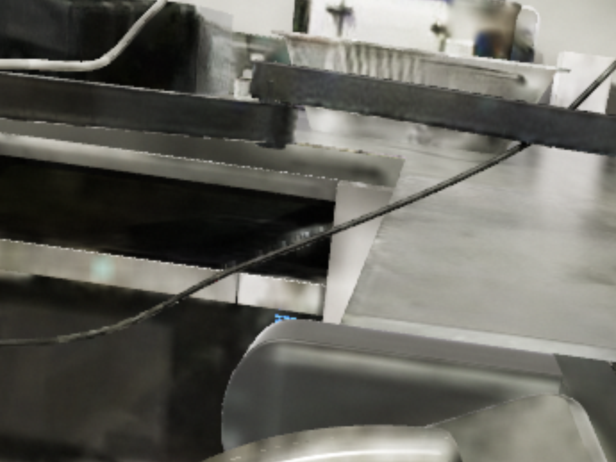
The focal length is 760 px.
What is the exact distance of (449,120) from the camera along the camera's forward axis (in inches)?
15.96

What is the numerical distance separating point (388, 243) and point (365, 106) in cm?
9.4

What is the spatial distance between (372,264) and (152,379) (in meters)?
0.631

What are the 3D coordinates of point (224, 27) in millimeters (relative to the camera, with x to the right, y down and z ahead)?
(-126, -312, 1229)

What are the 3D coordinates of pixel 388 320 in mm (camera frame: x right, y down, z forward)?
(27, 30, 250)

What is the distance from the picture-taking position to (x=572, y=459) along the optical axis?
148mm

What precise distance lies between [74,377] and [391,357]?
776 mm

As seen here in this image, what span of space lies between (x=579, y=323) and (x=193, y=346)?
661 mm

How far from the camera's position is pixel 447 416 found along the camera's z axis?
205 mm

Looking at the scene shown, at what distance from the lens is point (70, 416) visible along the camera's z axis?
0.922 meters

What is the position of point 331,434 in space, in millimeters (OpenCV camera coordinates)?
(4, 32, 119)

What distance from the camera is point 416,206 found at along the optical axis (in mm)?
467

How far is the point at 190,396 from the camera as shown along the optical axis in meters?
0.891

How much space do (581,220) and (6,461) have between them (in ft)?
2.525

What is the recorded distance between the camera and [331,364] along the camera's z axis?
0.682 feet

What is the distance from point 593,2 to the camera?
1.220 metres

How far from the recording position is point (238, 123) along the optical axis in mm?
429
